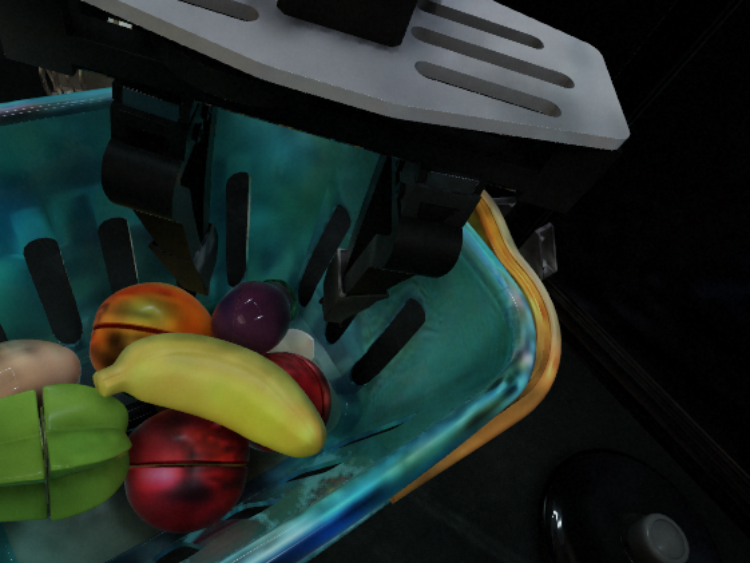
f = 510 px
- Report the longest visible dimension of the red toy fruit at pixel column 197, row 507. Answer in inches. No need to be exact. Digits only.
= 2
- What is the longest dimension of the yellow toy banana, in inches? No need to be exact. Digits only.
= 3
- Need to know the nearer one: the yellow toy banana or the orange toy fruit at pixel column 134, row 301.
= yellow toy banana
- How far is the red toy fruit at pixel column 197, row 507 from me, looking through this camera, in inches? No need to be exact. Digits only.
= 8
